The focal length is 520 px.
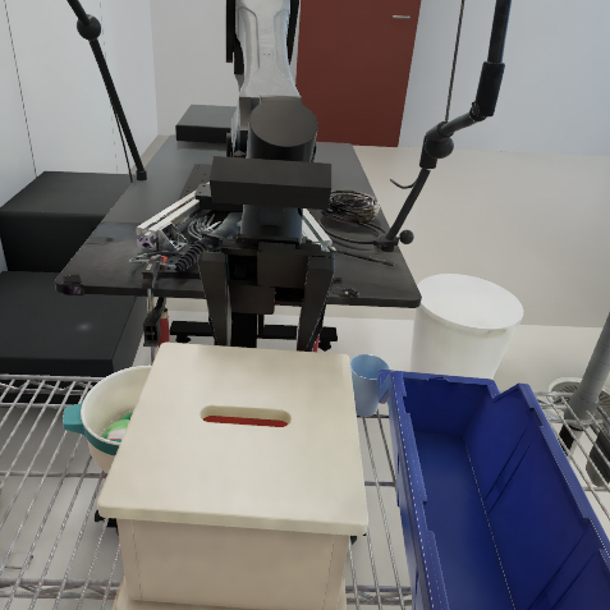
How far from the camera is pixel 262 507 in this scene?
0.968ft

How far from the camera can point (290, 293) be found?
48.3 centimetres

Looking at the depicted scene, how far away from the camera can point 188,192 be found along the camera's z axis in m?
1.180

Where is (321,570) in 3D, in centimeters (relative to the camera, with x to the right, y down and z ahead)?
(0.9, 15.9, 32.7)

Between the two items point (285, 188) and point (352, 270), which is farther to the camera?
point (352, 270)

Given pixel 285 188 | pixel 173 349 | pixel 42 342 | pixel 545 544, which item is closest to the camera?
pixel 285 188

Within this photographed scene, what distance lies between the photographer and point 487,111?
2.240 feet

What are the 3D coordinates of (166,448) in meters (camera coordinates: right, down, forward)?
(-0.085, 0.087, 0.323)

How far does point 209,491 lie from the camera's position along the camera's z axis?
0.985 feet

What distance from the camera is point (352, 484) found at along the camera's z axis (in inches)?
12.34

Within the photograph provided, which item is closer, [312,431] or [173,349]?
[312,431]

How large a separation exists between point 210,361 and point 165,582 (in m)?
0.145

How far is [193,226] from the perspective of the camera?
989 millimetres

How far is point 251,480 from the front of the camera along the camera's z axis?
0.309 m

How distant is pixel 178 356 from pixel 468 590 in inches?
13.44

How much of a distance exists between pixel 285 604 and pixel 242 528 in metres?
0.078

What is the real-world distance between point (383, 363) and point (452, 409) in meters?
0.096
